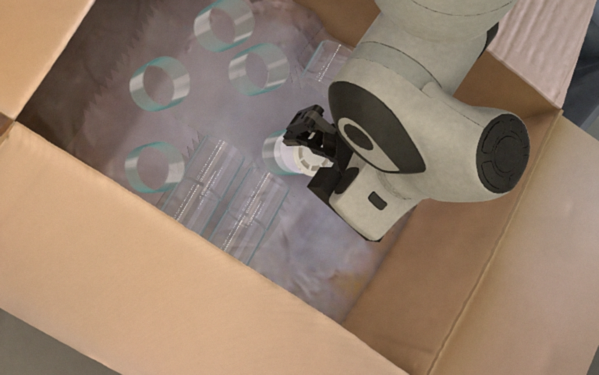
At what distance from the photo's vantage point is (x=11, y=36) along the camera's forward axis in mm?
888

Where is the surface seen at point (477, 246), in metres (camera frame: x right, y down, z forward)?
(0.197, 0.065, 1.113)

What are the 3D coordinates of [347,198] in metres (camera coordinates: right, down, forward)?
(0.046, 0.011, 0.961)

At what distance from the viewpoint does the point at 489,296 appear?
1.073 meters

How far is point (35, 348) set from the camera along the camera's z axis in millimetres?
1734

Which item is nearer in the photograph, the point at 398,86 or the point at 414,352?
the point at 398,86

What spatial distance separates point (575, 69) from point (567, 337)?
0.648m

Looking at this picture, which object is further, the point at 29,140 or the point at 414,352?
the point at 414,352

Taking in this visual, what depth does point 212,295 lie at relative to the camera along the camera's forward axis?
3.163 ft

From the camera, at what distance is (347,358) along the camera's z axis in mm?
1012

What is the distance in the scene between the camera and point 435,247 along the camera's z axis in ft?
3.878

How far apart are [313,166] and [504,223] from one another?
0.740 feet

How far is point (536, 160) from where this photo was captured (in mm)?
1113

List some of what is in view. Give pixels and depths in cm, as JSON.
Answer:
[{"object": "clear plastic casing", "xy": [140, 186], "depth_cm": 111.1}]

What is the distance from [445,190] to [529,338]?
0.910ft

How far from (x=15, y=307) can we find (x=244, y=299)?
0.703 ft

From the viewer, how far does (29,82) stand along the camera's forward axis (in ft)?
2.921

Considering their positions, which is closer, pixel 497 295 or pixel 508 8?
pixel 508 8
